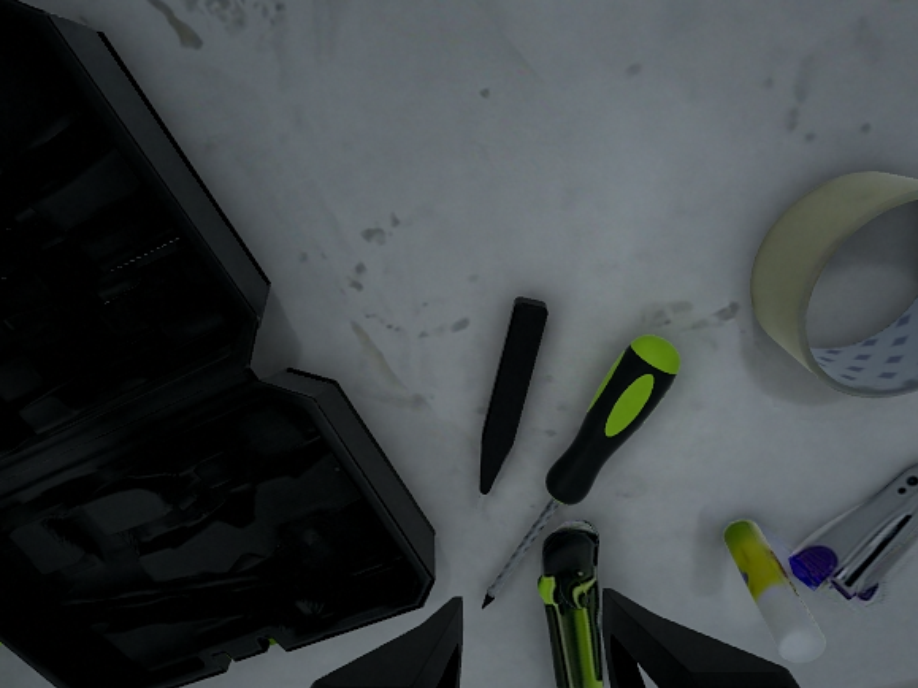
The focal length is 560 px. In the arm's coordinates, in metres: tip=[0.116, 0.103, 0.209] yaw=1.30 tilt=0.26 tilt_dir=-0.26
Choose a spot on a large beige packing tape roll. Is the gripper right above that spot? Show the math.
Large beige packing tape roll: at (795, 265)
Going straight down, the gripper lands at: (521, 405)
Gap right in the image ≈ 0.108 m
Gap up in the image ≈ 0.082 m
Image right, in the arm's axes = (cos(yaw), sin(yaw)) = (cos(1.30), sin(1.30)) = (0.267, 0.964)
Image up, in the arm's axes = (-sin(yaw), cos(yaw)) = (-0.964, 0.267)
Move = gap right × image right + gap up × image up = 0.108 × (0.267, 0.964) + 0.082 × (-0.964, 0.267) = (-0.050, 0.126) m
Target = tip + move = (0.116, 0.103) + (-0.050, 0.126) = (0.066, 0.229) m
Length of the move = √((-0.050)² + 0.126²) = 0.136 m
Lined up (within 0.02 m)? 0.136 ≥ 0.02, so no
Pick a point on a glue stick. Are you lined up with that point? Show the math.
Glue stick: at (752, 568)
Going straight down, the gripper lands at: (521, 405)
Gap right in the image ≈ 0.120 m
Gap up in the image ≈ -0.079 m
Image right, in the arm's axes = (cos(yaw), sin(yaw)) = (cos(1.30), sin(1.30)) = (0.267, 0.964)
Image up, in the arm's axes = (-sin(yaw), cos(yaw)) = (-0.964, 0.267)
Move = gap right × image right + gap up × image up = 0.120 × (0.267, 0.964) + (-0.079) × (-0.964, 0.267) = (0.108, 0.095) m
Target = tip + move = (0.116, 0.103) + (0.108, 0.095) = (0.224, 0.198) m
Length of the move = √(0.108² + 0.095²) = 0.144 m
Lined up (within 0.02 m)? 0.144 ≥ 0.02, so no
